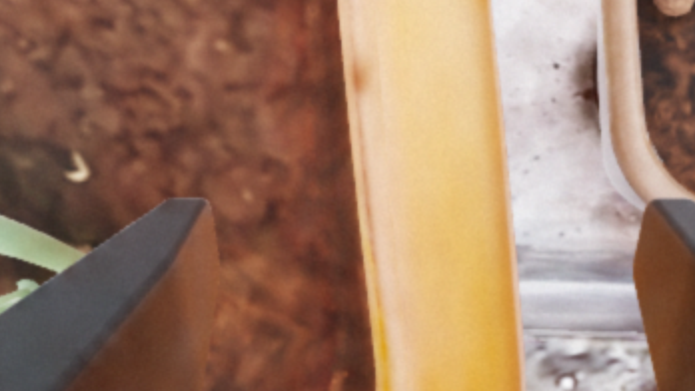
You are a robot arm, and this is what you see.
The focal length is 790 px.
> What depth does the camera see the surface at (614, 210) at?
49.7 centimetres
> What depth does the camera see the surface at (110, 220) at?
15.4 centimetres
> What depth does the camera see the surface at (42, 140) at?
15.0 centimetres
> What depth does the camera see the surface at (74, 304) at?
6.1 centimetres
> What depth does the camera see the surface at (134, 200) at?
15.2 centimetres
